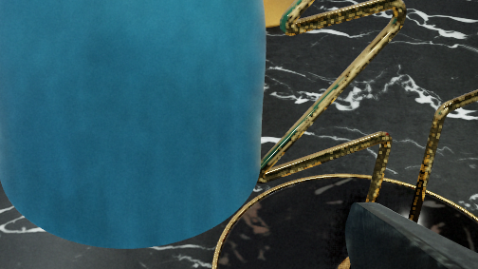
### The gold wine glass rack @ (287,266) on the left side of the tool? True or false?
false

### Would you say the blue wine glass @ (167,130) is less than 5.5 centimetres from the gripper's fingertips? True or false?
true

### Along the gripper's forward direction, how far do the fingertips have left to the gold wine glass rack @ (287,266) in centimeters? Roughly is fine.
9

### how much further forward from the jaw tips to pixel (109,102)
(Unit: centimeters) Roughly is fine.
3

